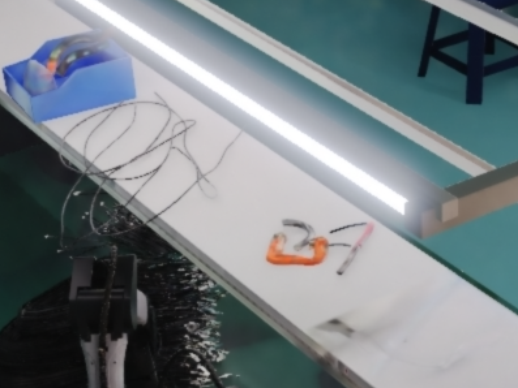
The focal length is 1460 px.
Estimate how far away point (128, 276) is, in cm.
217.0
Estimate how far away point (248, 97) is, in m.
1.554
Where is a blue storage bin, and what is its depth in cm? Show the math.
Location: (107, 65)
Opposite edges: (6, 90), (131, 59)
Size in pixels = sqrt((131 - 6)^2 + (90 - 59)^2) = 129 px
Real size: about 26.7 cm
Depth = focal length * real size / size in pixels = 1460 * 26.7 / 129 = 302.2 cm
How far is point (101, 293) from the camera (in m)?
2.150
